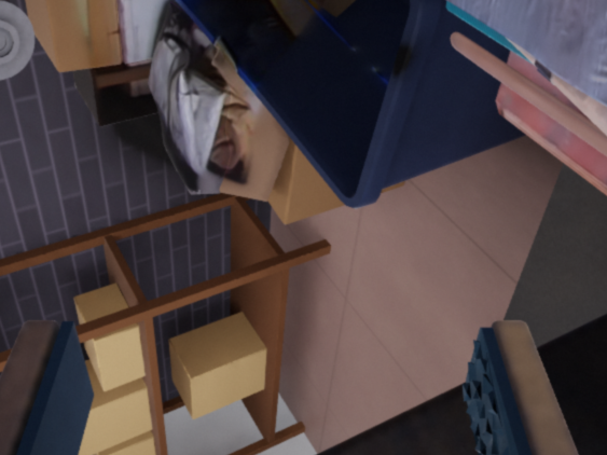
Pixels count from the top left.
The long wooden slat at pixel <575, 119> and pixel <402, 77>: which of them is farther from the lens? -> Pixel <402, 77>.
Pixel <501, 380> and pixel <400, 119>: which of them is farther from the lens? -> Pixel <400, 119>.
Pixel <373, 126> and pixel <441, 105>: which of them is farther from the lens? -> Pixel <373, 126>.
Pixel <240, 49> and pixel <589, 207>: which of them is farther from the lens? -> Pixel <240, 49>.
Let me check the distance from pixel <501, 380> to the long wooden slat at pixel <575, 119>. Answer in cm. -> 40.5 centimeters.
